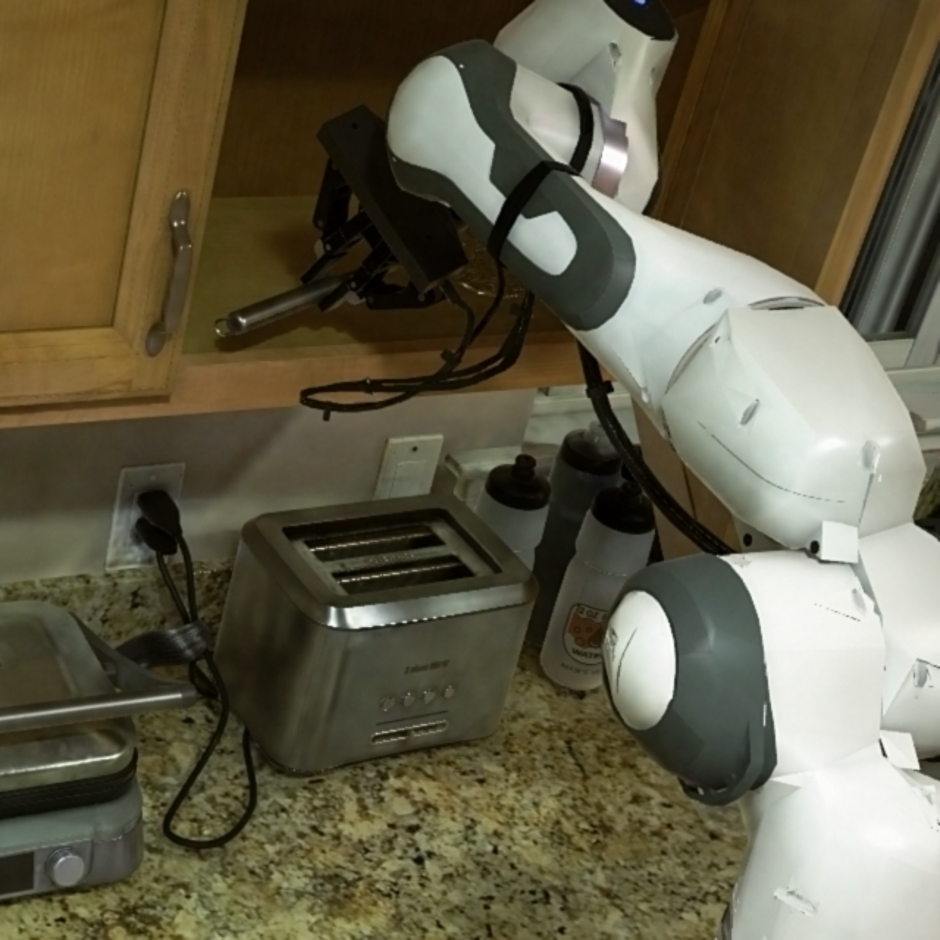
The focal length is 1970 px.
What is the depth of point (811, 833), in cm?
92.2
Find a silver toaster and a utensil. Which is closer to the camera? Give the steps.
Silver toaster: pixel (341, 597), depth ≈ 180.7 cm
Utensil: pixel (240, 323), depth ≈ 142.9 cm
Compare the depths: 142.9 < 180.7
Answer: utensil
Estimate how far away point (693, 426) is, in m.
1.01
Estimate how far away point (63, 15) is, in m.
1.26
